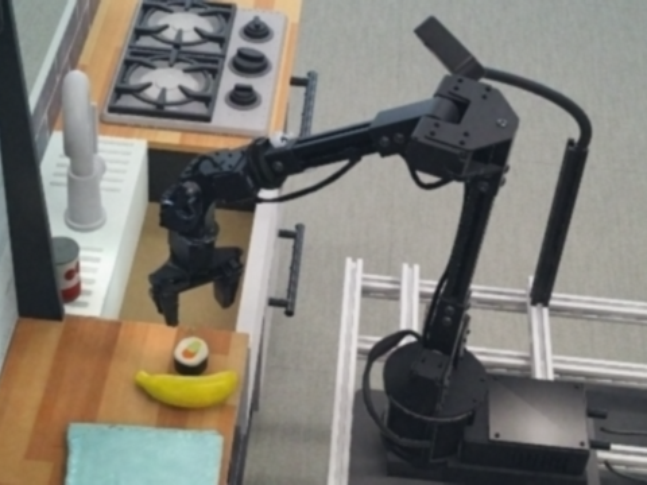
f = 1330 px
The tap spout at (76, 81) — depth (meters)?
1.37
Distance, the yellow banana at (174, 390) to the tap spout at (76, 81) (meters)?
0.33
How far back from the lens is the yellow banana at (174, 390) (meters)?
1.33
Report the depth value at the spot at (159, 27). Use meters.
1.80
